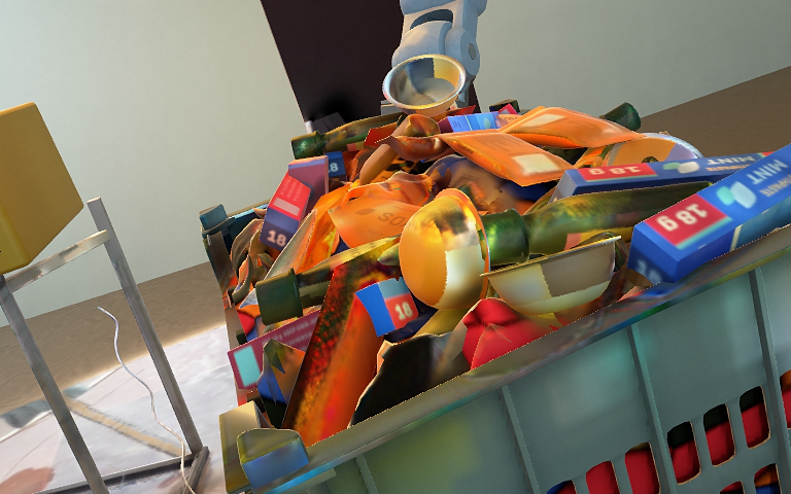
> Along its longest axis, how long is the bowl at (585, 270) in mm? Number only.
42
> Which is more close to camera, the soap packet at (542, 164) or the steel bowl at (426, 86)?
soap packet
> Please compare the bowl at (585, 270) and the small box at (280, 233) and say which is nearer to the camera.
bowl
